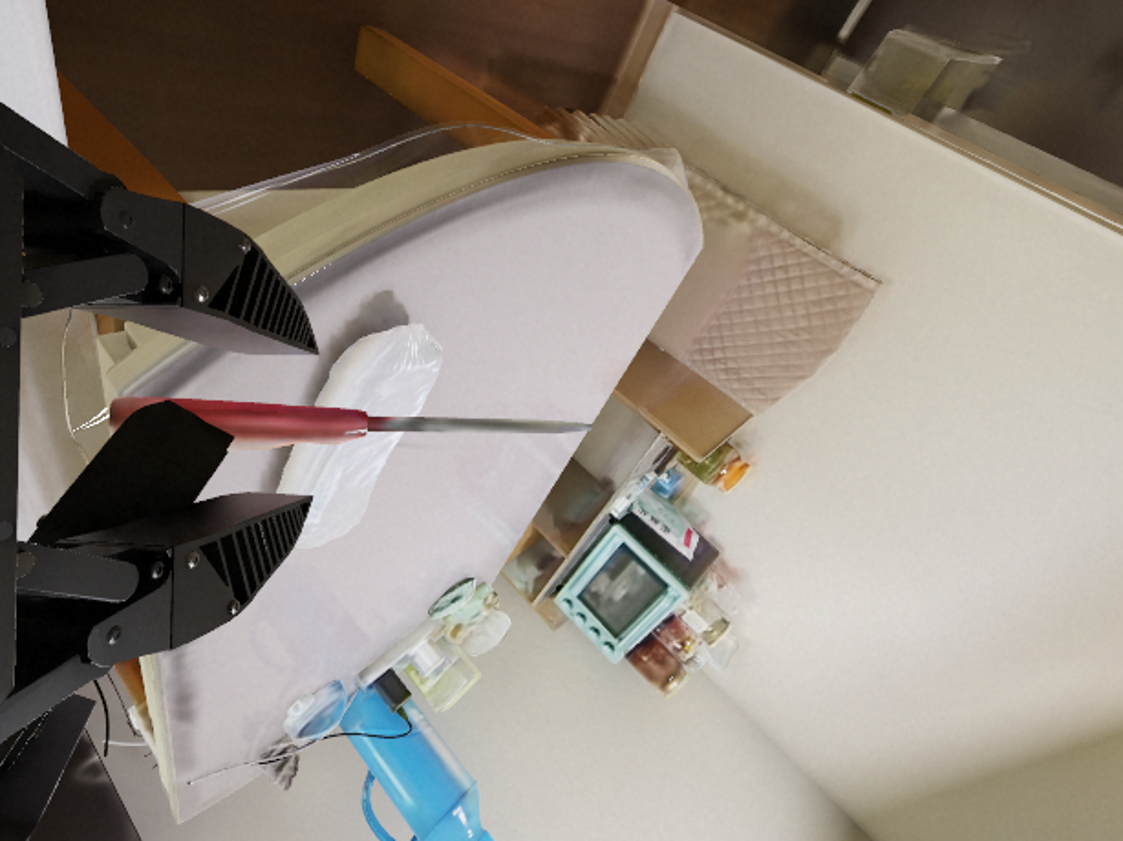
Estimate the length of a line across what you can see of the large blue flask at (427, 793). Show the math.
True size ≈ 20.0 cm
Opposite edges: (369, 826), (467, 771)
Size in pixels = √((467 − 369)² + (826 − 771)²) = 112 px
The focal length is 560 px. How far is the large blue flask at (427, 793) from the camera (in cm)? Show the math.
Depth = focal length × true size / size in pixels = 560 × 20.0 / 112 = 100.0 cm
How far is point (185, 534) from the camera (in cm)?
13.0
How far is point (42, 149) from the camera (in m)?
0.089
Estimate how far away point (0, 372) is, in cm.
7.0
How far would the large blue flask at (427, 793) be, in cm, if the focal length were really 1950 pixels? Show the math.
Depth = focal length × true size / size in pixels = 1950 × 20.0 / 112 = 348.2 cm
